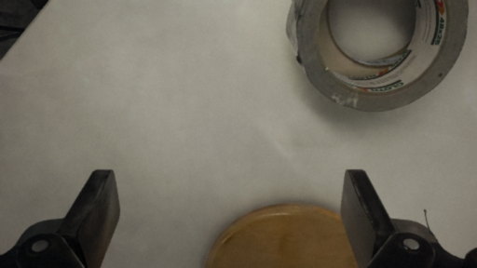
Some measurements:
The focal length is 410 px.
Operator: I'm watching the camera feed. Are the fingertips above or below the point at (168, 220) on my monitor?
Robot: above
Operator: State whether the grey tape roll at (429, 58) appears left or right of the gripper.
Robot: right
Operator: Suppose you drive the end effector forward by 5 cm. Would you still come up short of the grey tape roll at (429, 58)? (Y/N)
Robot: Y
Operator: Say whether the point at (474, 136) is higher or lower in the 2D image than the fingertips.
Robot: higher
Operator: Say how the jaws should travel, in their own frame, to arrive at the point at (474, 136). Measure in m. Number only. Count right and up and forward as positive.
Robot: (0.201, -0.067, 0.162)
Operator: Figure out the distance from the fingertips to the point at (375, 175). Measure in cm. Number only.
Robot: 22.8
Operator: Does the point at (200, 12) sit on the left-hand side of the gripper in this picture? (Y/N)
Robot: Y
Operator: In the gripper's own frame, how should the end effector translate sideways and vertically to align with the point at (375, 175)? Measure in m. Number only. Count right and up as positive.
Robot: (0.124, -0.104)
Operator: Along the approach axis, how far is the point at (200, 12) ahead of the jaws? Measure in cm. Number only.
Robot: 18.4
